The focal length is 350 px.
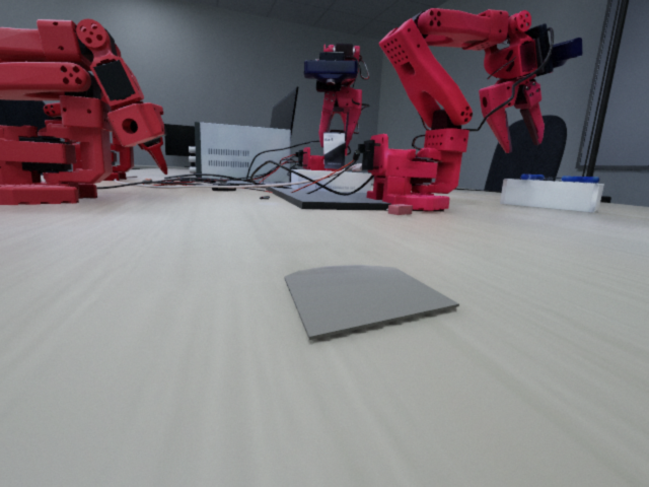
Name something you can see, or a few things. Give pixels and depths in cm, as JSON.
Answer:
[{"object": "flat grey slab", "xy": [345, 298], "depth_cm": 12.3}, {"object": "small box", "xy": [337, 160], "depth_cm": 61.3}, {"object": "blue handled pliers", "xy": [535, 177], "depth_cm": 60.7}]

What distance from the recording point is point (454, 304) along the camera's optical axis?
123 millimetres

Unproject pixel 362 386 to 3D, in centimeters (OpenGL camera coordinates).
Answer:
(0.8, -3.1, -7.8)

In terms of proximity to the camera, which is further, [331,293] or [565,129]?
[565,129]

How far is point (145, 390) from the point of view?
7.3 cm

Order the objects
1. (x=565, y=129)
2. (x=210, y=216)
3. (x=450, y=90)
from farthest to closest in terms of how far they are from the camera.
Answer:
1. (x=565, y=129)
2. (x=450, y=90)
3. (x=210, y=216)

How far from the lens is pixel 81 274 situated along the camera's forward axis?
0.142 m

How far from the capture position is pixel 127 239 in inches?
8.10

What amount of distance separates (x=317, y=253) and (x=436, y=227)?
0.157 metres

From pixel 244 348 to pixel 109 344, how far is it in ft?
0.113

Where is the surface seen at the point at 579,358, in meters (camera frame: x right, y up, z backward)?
(0.069, -0.031, -0.095)

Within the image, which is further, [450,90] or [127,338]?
[450,90]

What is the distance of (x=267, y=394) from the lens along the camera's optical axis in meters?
0.073

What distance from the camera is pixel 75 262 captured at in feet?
0.517

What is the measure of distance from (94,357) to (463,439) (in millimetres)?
83

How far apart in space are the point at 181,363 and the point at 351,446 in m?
0.045

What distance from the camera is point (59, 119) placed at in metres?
0.703

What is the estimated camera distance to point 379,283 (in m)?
0.142
